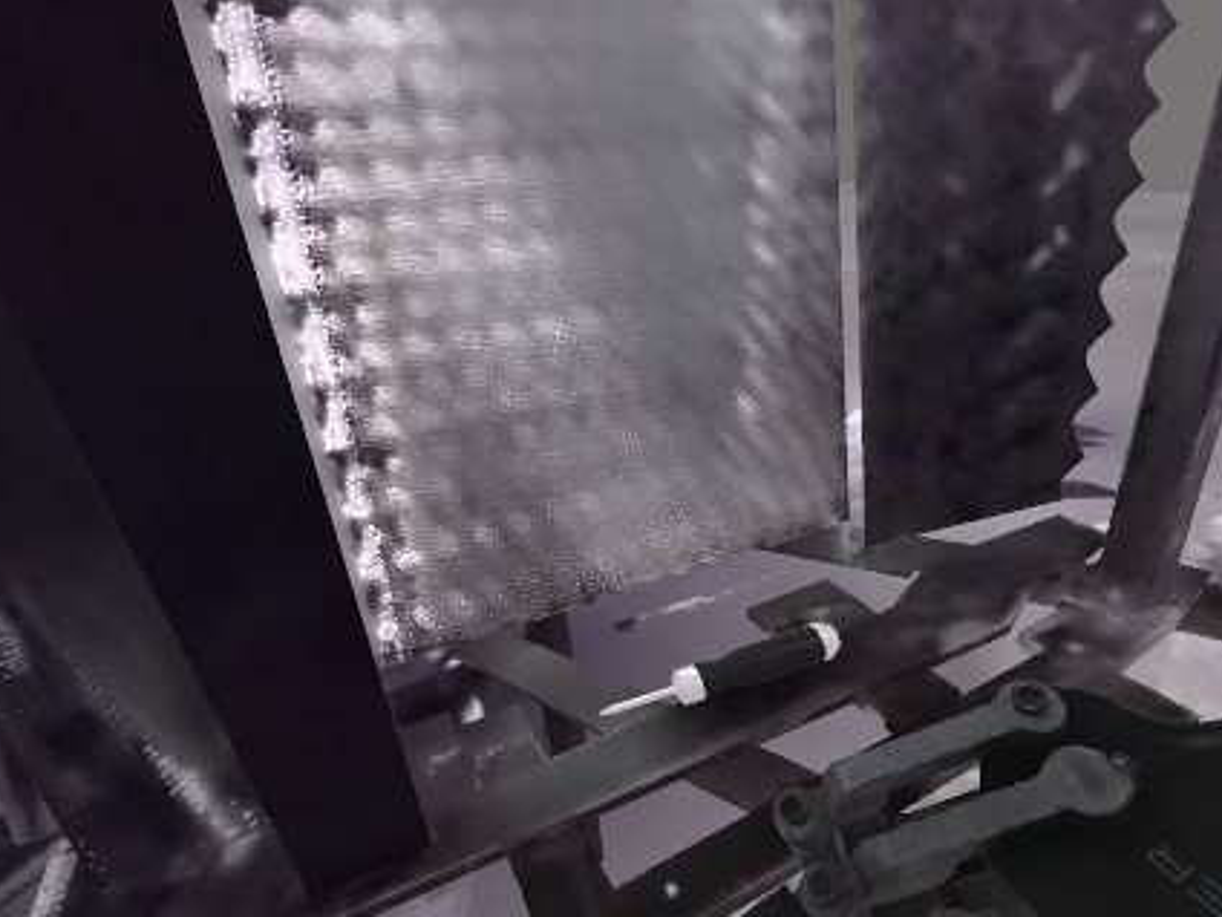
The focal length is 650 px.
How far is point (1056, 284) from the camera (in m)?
0.229
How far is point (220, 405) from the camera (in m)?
0.147
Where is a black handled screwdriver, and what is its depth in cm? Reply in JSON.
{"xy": [707, 673], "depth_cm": 25.5}
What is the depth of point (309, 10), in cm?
14.5
